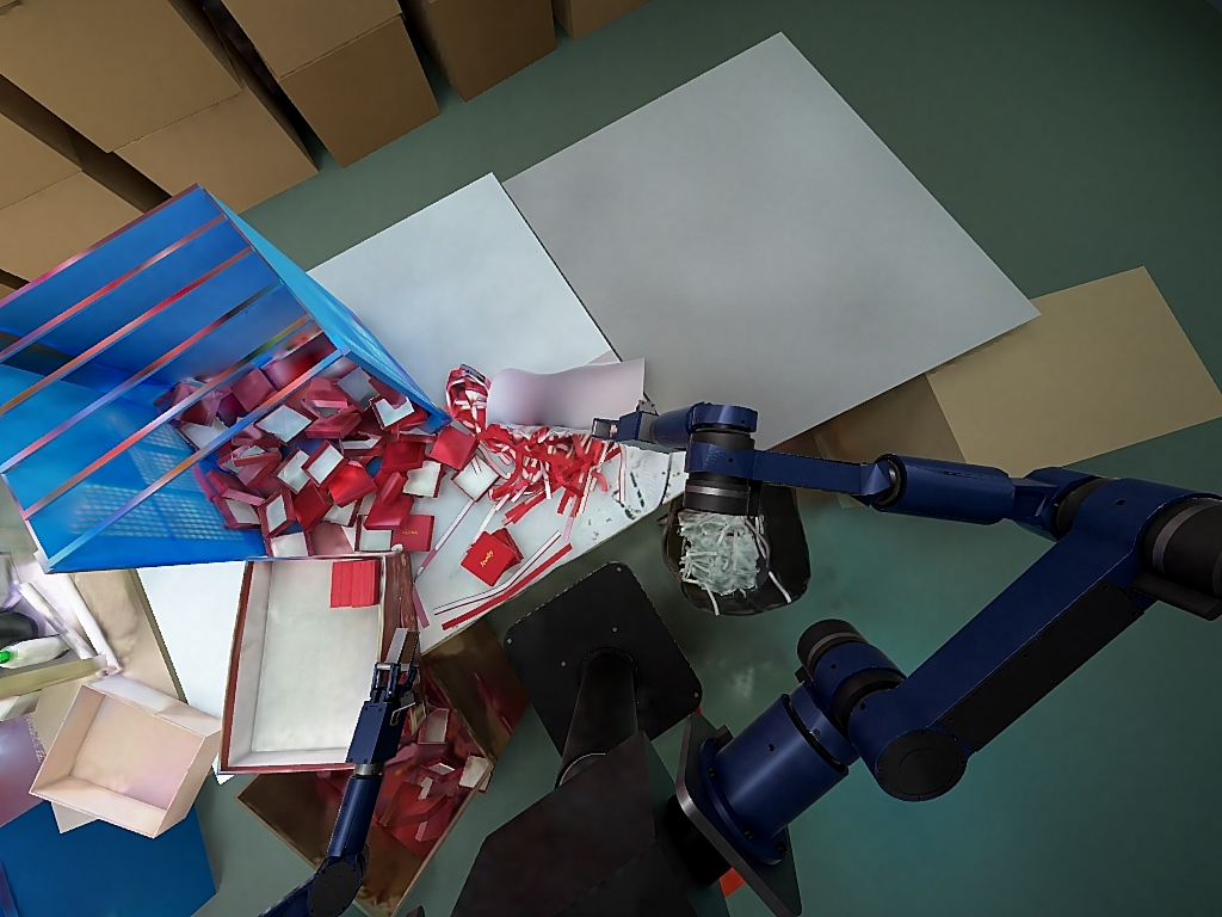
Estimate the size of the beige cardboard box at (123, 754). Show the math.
Physical size ≈ 33.6 cm
Edge pixels: (59, 727), (200, 788)
Apparent size = √((200 - 59)² + (788 - 727)²) = 154 px
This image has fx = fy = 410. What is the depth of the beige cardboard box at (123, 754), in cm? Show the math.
Depth = focal length × physical size / apparent size = 410 × 33.6 / 154 = 89.5 cm
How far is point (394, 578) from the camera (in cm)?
88.4
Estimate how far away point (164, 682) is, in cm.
97.5
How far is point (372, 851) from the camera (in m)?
1.17
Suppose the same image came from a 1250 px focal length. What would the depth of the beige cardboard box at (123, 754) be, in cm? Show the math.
Depth = focal length × physical size / apparent size = 1250 × 33.6 / 154 = 272.7 cm
